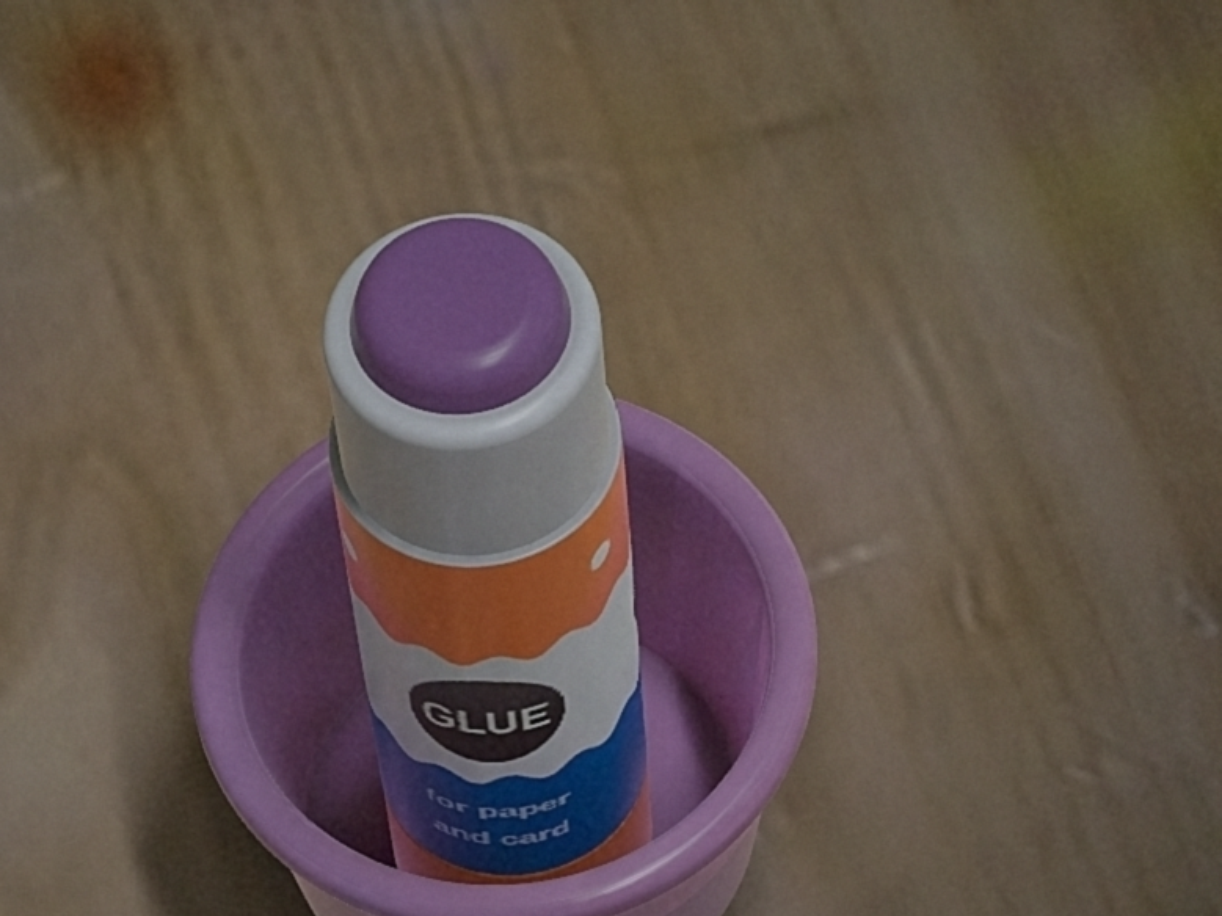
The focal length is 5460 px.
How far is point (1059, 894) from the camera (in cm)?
57.1
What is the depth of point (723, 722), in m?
0.576
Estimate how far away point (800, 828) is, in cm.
57.7
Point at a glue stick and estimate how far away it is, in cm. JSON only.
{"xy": [425, 444], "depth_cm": 48.6}
